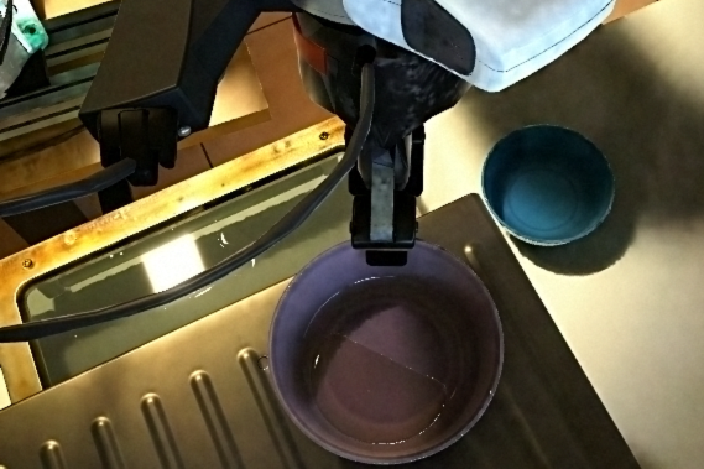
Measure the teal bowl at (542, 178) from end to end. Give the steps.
Real span ≈ 11.3 cm
Endpoints: (487, 204), (609, 163)
Apparent span = √((609 − 487)² + (204 − 163)²) = 129 px
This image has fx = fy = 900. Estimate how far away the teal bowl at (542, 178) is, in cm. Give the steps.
Distance from the camera = focal length × real span ÷ apparent span = 900 × 11.3 ÷ 129 = 78.8 cm
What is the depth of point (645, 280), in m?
0.79
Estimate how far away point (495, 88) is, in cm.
29.0
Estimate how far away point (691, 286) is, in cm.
78.4
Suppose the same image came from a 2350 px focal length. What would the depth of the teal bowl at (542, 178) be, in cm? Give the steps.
Distance from the camera = focal length × real span ÷ apparent span = 2350 × 11.3 ÷ 129 = 205.9 cm
